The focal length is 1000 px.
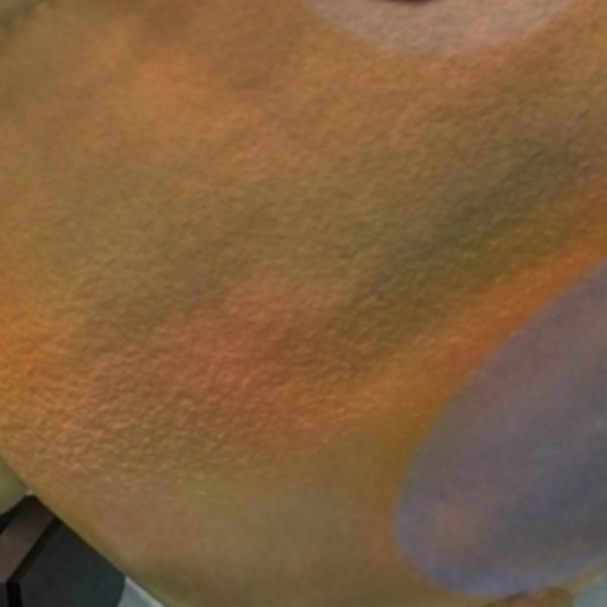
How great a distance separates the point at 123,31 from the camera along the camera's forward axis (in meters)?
0.087

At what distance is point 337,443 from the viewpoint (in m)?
0.094

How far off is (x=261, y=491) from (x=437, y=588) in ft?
0.091

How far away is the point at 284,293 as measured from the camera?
0.087 metres

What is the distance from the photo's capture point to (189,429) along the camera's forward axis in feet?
0.309

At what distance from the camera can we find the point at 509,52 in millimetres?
79

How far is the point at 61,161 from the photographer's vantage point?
89 mm

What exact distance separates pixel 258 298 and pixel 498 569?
1.93 inches

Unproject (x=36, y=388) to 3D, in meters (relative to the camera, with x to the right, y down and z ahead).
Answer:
(-0.025, 0.008, 0.099)

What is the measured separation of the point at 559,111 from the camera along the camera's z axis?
8.1cm

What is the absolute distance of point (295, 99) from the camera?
0.082m

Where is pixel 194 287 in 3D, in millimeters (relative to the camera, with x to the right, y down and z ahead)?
(-9, -1, 88)

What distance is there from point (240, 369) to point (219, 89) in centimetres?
2.5

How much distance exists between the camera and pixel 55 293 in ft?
0.303

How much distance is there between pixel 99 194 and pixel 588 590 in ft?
0.427

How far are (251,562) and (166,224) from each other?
4.0 centimetres

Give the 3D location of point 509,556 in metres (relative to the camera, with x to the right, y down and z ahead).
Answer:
(0.024, 0.029, 0.114)
